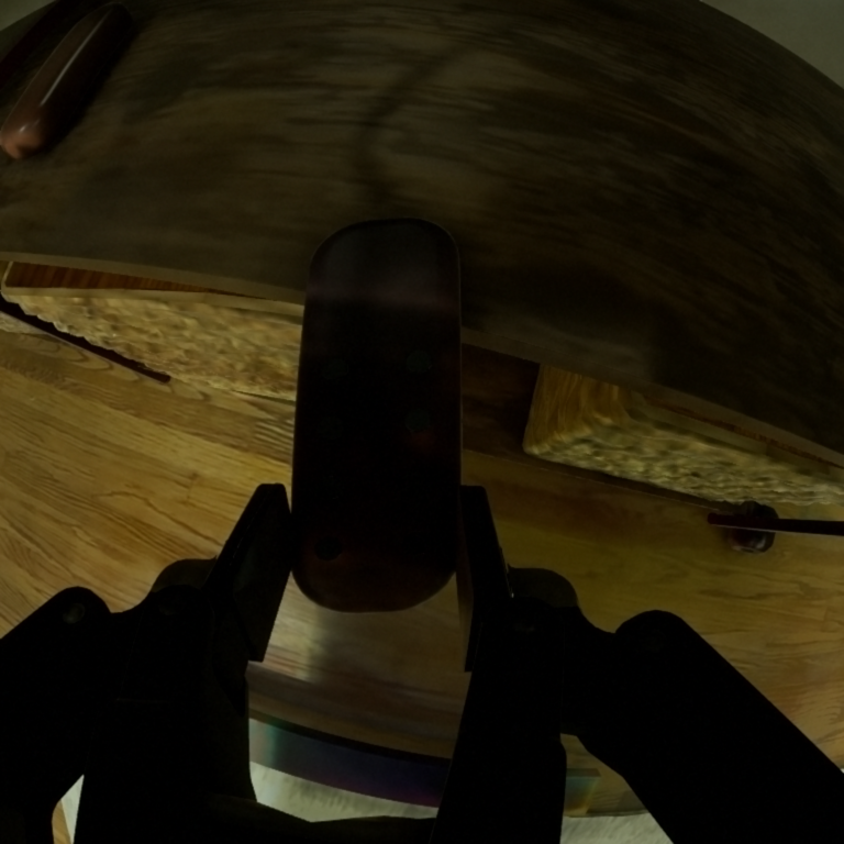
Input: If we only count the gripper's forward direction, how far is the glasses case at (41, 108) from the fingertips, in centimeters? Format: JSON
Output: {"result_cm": 9.7}
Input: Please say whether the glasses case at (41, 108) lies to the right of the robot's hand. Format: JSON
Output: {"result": false}
